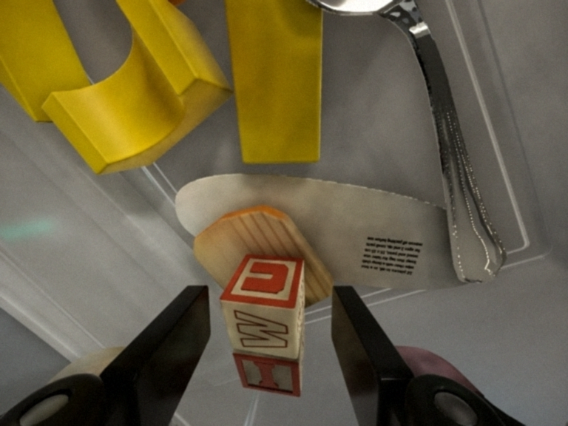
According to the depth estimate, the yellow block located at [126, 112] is 82 millimeters from the camera.
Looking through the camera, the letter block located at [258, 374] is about 95 millimeters away.
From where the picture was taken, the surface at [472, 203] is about 75 millimeters away.
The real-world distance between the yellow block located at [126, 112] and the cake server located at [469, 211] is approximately 141 millimeters.
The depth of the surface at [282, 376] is 92 millimeters.
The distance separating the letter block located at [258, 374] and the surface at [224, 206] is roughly 83 millimeters.
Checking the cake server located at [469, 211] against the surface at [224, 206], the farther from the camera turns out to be the surface at [224, 206].
